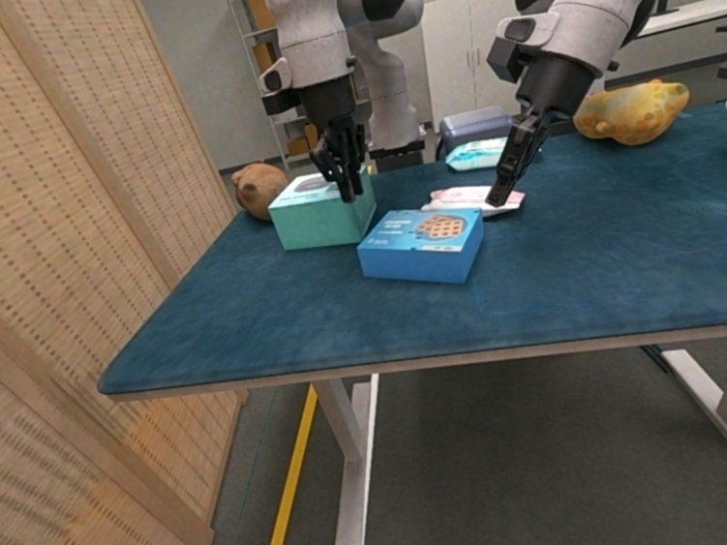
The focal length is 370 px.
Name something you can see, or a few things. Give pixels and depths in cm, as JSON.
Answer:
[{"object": "blue cookie box", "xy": [410, 254], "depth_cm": 52.7}, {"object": "teal wet wipes pack", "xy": [461, 162], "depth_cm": 86.3}, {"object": "yellow plush toy", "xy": [620, 107], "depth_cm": 75.0}]

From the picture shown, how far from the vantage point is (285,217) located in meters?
0.70

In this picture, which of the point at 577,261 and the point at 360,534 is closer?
the point at 577,261

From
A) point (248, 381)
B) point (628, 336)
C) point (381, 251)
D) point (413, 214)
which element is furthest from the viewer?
point (413, 214)

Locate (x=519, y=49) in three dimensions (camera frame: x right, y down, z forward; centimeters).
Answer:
(18.4, -26.2, 44.4)

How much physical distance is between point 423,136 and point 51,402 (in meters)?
1.10

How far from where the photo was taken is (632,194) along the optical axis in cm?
61.6

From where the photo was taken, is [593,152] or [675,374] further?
[675,374]

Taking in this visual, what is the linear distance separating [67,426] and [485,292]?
2.696 ft

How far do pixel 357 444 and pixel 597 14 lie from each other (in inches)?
42.69

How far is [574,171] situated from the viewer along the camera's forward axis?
2.426 feet

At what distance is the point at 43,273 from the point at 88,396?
10.68 inches

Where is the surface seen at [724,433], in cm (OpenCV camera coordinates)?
(95.3, 42.6, 96.3)

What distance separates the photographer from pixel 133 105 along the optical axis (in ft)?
3.69

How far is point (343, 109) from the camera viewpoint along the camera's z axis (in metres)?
0.51

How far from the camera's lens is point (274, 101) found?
0.52 metres

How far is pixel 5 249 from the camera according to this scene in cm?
68.8

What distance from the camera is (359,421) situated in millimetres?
1238
